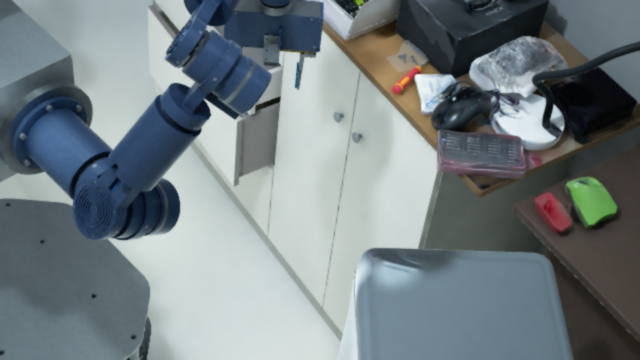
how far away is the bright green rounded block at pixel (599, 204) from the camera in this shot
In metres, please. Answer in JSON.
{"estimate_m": 2.06}
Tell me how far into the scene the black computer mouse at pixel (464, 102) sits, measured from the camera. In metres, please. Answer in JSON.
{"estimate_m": 2.08}
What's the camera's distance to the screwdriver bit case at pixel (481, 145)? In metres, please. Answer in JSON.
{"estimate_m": 2.04}
